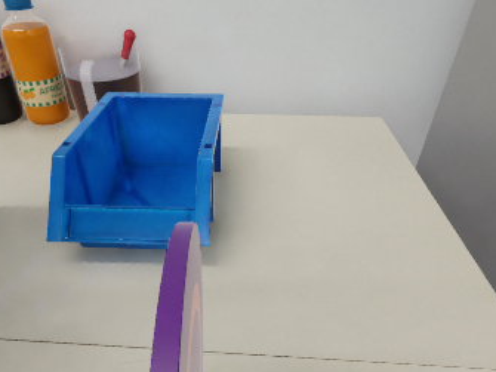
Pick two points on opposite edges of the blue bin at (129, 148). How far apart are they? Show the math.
Actual size ~ 12.2 cm
Edge pixels: (51, 166), (214, 173)
Apparent size = sqrt((214 - 51)**2 + (173 - 166)**2) = 163 px
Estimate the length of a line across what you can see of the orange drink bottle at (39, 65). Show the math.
Actual size ~ 5.5 cm
Edge pixels: (13, 72), (57, 61)
Apparent size = sqrt((57 - 13)**2 + (72 - 61)**2) = 45 px
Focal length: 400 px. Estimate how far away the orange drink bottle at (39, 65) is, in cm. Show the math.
Distance from the camera = focal length * actual size / apparent size = 400 * 5.5 / 45 = 48.9 cm
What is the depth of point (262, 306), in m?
0.280
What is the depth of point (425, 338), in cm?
25.7
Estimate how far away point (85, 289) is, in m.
0.294
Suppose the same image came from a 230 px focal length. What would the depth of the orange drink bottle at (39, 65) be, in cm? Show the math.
Distance from the camera = focal length * actual size / apparent size = 230 * 5.5 / 45 = 28.1 cm
